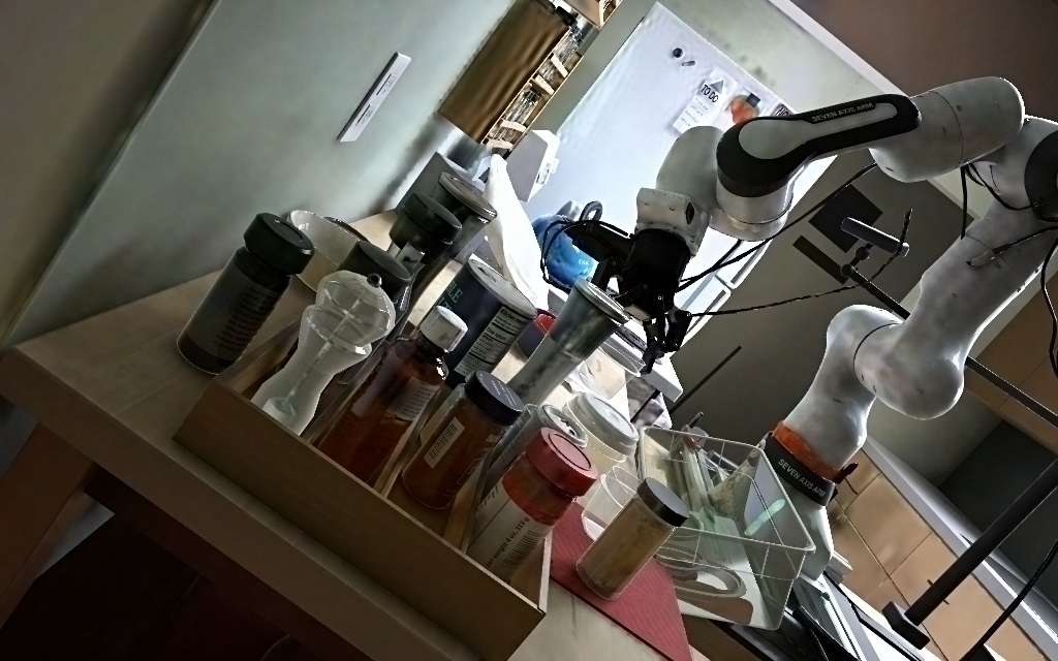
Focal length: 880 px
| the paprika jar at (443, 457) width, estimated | 4.5 cm |
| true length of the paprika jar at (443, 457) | 11.2 cm |
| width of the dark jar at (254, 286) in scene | 4.5 cm |
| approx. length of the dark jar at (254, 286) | 12.8 cm |
